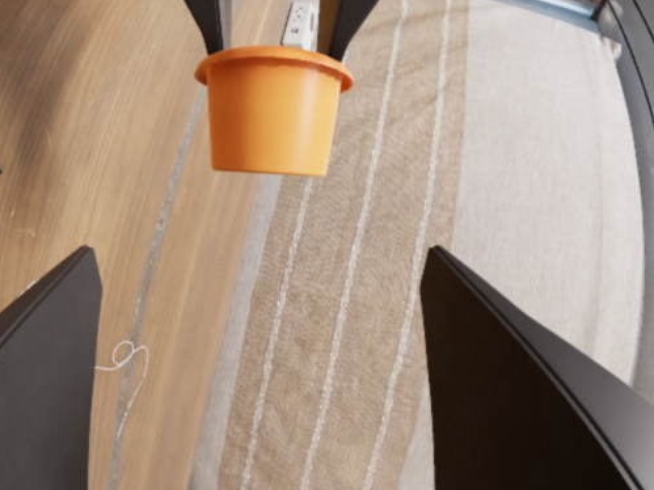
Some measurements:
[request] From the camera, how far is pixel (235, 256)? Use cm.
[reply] That's 59.7 centimetres.
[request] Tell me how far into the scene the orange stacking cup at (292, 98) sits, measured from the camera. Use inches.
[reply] Around 4.1 inches.
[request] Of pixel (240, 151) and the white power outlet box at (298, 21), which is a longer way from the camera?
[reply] That would be the white power outlet box at (298, 21).
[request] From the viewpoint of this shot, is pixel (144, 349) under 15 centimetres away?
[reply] no
